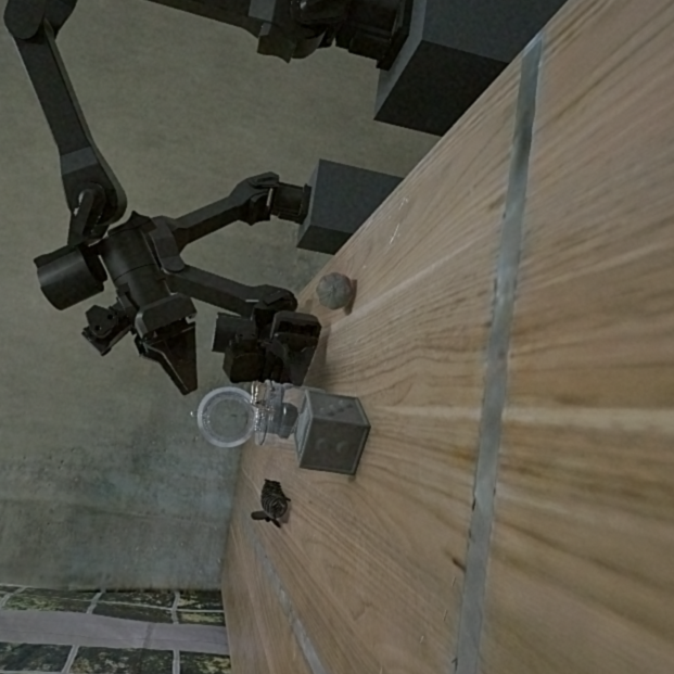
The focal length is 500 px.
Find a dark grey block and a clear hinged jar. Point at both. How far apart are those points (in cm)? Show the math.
Dark grey block: at (333, 425), depth ≈ 44.6 cm
Clear hinged jar: at (279, 414), depth ≈ 58.4 cm
Gap in the image plane ≈ 4.7 cm
Depth gap = 58.4 - 44.6 = 13.8 cm
Distance = √(gap in the image plane² + depth gap²) = √(4.7² + 13.8²) = 14.6 cm
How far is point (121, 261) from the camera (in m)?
0.581
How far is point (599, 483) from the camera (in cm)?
19.1
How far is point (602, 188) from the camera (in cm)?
21.6
